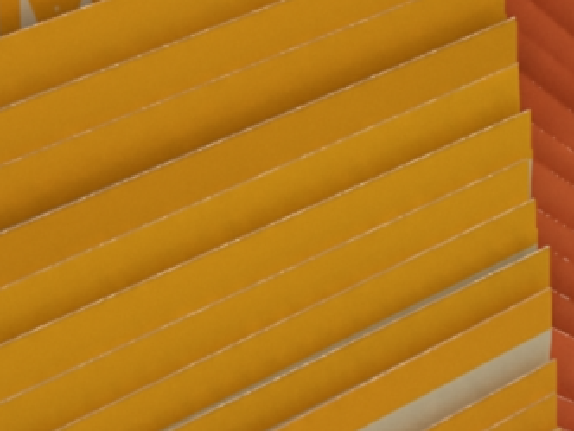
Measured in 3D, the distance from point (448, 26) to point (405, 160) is 3 cm.
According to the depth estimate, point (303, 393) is 31 cm from the camera.
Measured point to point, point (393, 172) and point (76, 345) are 9 cm apart.
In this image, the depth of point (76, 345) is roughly 28 cm.
